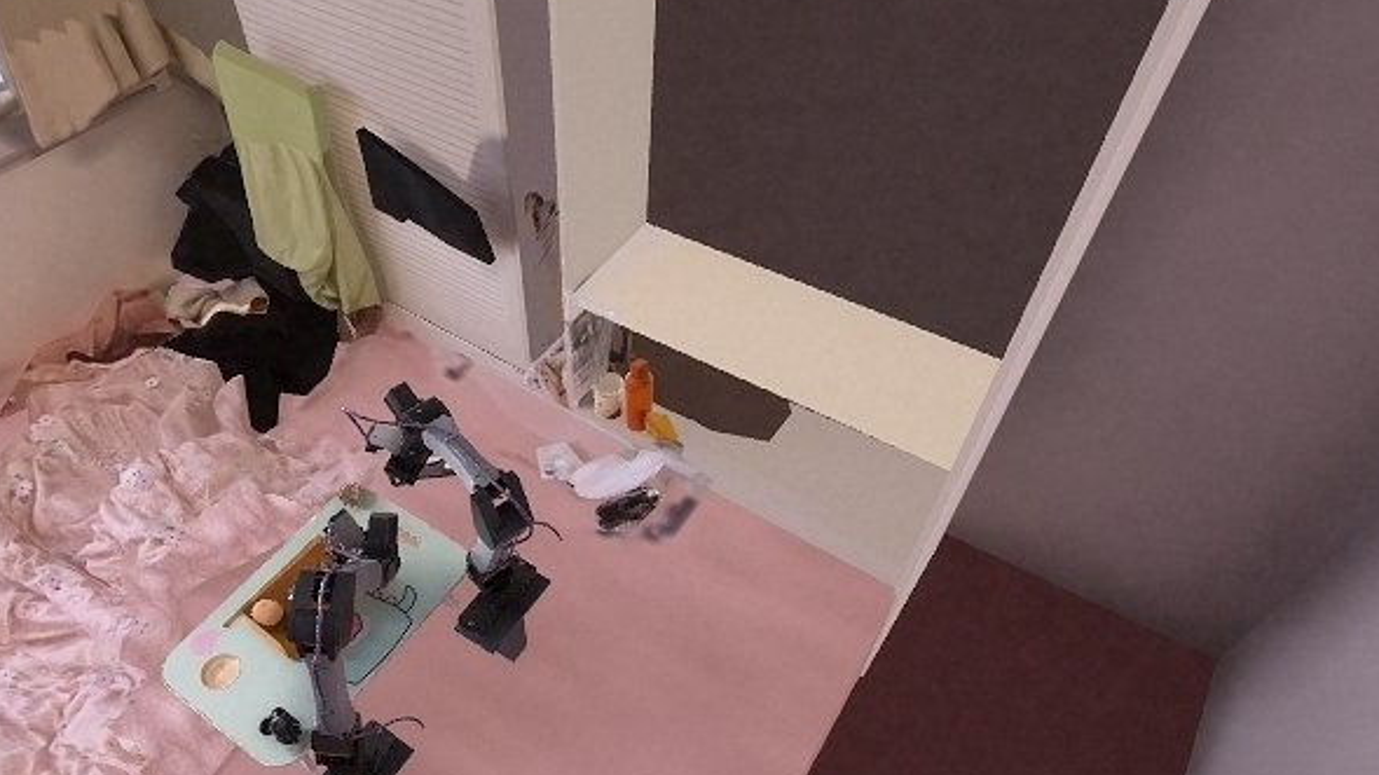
Q: The duvet at (x=15, y=584) or the light green cloth at (x=307, y=223): which one is farther away from the camera? Tell me briefly.
A: The light green cloth is the farther one.
Q: How long is it, the light green cloth at (x=307, y=223)? Tell me briefly.
A: About 0.73m, I think.
Q: At what distance from the camera does the black clothes at (x=221, y=251) appear? Tell me briefly.
A: Approximately 2.81m.
